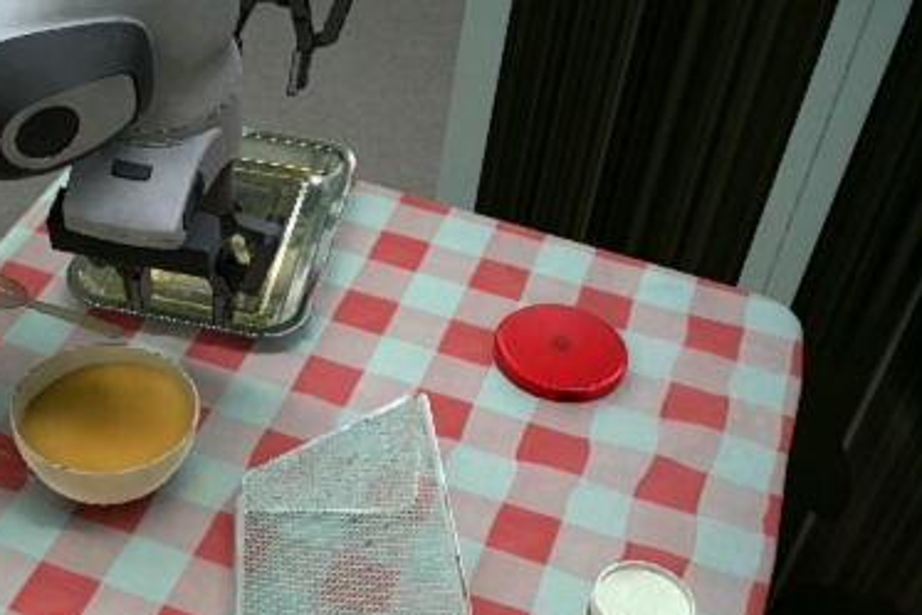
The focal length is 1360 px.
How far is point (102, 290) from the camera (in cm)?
101.1
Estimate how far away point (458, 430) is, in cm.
93.2
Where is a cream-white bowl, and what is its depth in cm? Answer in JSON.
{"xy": [43, 371], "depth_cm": 86.9}
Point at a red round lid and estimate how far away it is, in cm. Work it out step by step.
Pixel: (545, 366)
Endpoints: (492, 353), (627, 353)
Span in pixels = 627 - 492 = 135 px
Physical span ≈ 9.8 cm
Distance from the camera = focal length * physical span / span in pixels = 1360 * 9.8 / 135 = 98.7 cm
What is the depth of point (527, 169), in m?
1.832
